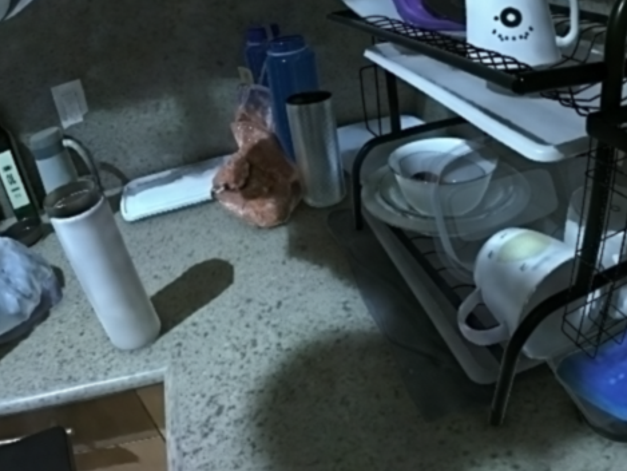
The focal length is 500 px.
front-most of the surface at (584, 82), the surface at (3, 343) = the surface at (584, 82)
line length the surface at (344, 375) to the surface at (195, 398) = 6.7 in
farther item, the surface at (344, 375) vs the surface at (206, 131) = the surface at (206, 131)
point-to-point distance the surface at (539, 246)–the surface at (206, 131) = 32.2 in
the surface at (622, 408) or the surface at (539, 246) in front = the surface at (622, 408)
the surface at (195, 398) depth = 21.5 in
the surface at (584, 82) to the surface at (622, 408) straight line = 10.1 in
